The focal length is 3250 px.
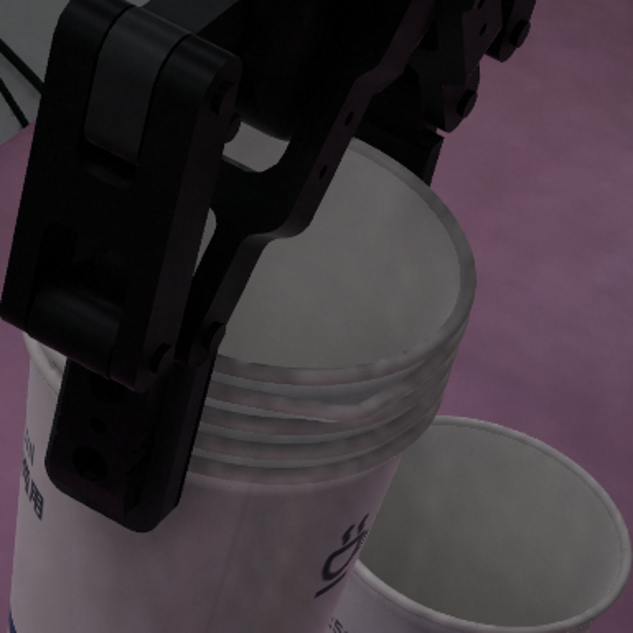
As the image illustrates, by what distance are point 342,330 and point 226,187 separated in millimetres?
95

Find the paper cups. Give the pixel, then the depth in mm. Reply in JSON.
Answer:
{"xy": [216, 450], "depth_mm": 521}

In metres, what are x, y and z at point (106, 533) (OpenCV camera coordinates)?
(-0.035, 0.036, 0.544)

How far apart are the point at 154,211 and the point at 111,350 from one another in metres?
0.027

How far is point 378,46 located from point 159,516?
8.8 cm

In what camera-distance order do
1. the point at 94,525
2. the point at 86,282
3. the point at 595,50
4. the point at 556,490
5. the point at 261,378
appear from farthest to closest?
the point at 595,50 > the point at 556,490 > the point at 94,525 > the point at 261,378 > the point at 86,282

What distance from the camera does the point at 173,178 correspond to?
45.3cm

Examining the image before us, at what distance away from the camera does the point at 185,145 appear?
0.449m

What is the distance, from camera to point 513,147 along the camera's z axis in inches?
40.56

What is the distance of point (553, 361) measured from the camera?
0.947 m

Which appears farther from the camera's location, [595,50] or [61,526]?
[595,50]

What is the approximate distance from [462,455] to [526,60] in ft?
1.046

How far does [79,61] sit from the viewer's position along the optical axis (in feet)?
1.481

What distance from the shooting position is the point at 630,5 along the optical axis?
43.90 inches

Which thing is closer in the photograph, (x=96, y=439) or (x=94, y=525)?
(x=96, y=439)

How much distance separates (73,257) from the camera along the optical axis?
0.486m

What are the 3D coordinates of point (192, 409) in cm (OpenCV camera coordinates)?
(-2.0, 1.5, 50.9)

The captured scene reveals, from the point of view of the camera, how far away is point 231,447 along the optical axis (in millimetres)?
521
